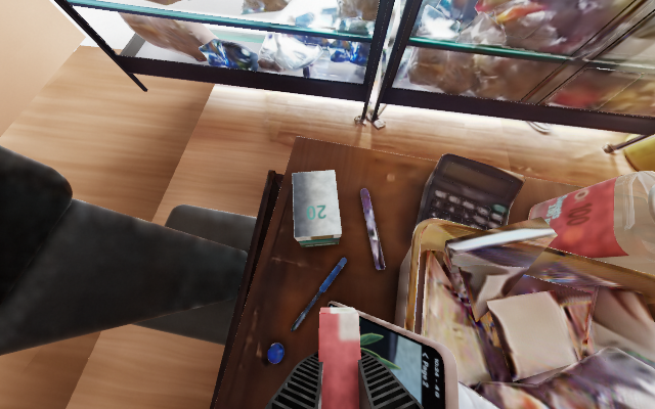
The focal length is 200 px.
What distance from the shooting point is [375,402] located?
0.09 metres

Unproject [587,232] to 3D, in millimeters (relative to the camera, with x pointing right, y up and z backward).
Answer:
(289, -31, -220)

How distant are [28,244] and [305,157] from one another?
0.33m

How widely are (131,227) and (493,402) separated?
0.49 meters

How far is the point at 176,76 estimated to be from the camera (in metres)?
1.21

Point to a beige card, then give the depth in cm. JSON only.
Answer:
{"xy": [526, 336], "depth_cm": 17.9}

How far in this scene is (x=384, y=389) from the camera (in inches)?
3.74

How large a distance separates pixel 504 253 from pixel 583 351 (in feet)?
0.40

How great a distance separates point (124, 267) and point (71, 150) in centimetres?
163.5

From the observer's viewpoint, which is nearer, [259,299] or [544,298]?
[544,298]

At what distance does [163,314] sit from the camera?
41.1 cm

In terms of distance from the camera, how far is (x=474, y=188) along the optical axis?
29.4 centimetres

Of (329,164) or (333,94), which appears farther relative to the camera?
(333,94)

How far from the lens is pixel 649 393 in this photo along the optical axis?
0.490ft

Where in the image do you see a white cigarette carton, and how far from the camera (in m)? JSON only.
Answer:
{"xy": [316, 224], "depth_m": 0.236}

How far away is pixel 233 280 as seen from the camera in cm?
68.3

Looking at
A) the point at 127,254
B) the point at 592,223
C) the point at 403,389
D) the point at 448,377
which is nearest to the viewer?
the point at 403,389

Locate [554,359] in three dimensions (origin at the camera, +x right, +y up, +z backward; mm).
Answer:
(198, -135, -173)

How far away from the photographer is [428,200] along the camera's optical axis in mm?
297
